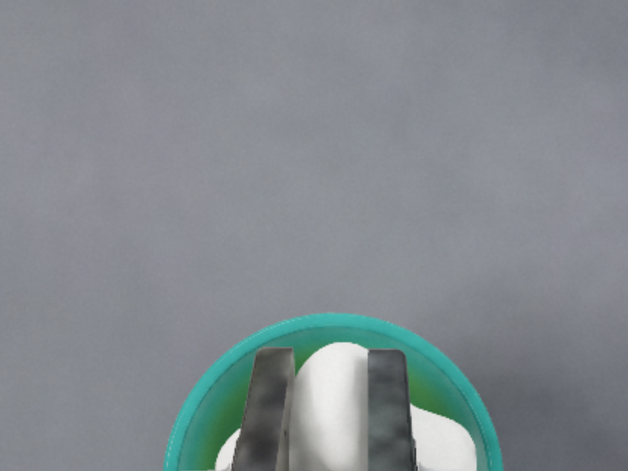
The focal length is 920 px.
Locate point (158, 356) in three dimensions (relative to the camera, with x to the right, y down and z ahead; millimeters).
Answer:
(-44, 34, 261)

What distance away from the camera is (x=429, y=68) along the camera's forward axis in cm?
28.3

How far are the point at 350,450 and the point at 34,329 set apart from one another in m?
0.149

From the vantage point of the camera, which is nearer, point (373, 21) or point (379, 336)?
point (379, 336)

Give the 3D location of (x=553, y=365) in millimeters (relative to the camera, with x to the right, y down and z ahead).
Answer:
(68, 37, 254)

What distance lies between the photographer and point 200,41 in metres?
0.288

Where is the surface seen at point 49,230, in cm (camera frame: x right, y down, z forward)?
(-7.7, -0.1, 27.2)

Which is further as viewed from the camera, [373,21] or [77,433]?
[373,21]

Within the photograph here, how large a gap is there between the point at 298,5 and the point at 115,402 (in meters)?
0.133

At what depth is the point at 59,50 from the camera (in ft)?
0.948

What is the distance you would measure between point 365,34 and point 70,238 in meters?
0.108

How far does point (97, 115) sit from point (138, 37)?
0.028m

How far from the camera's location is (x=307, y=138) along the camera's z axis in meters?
0.278

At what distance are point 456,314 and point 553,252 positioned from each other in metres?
0.034

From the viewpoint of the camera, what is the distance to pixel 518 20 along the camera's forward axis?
286 millimetres

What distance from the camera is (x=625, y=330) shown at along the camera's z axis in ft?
0.841

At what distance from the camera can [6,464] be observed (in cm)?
25.5

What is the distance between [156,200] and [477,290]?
97 millimetres

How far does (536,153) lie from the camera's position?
0.273 m

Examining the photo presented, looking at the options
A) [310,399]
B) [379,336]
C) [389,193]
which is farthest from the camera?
[389,193]

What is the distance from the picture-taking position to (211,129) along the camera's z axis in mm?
280

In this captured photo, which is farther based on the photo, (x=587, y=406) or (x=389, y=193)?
(x=389, y=193)

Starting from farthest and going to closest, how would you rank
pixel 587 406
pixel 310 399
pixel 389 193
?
pixel 389 193 → pixel 587 406 → pixel 310 399
